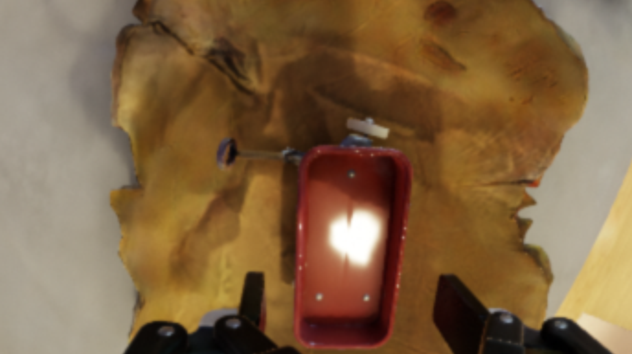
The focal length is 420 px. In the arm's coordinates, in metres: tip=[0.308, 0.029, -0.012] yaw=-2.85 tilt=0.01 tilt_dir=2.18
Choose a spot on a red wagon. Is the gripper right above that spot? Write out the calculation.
Red wagon: pixel (361, 189)
Where the gripper would land: (337, 253)
Error right in the image ~ 0.009 m
Error up in the image ~ 0.033 m
Image right, in the arm's axes = (cos(yaw), sin(yaw)) = (cos(-2.85), sin(-2.85)) = (-0.958, -0.287)
Image up, in the arm's axes = (-sin(yaw), cos(yaw)) = (0.287, -0.958)
Move = error right * image right + error up * image up = 0.009 * (-0.958, -0.287) + 0.033 * (0.287, -0.958) = (0.001, -0.034) m
Target = tip + move = (0.308, 0.029) + (0.001, -0.034) = (0.309, -0.005) m
Distance to move = sqrt(0.001**2 + (-0.034)**2) = 0.034 m
Lined up (within 0.02 m)? 0.034 >= 0.02, so no
